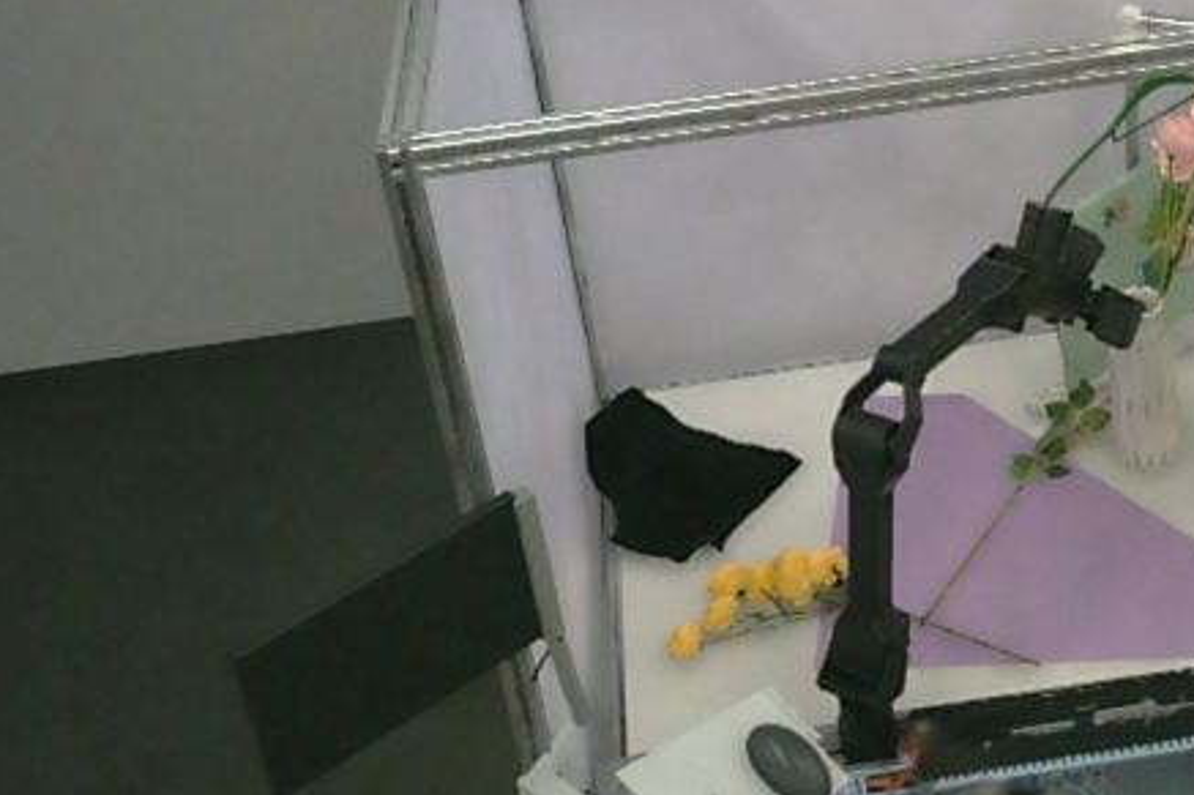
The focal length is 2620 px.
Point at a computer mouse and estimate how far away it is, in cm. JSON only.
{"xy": [796, 782], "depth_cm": 238.8}
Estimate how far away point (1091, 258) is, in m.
3.030
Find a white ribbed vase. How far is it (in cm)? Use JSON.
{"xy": [1146, 446], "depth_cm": 329.1}
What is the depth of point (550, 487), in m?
2.925
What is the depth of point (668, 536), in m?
3.261
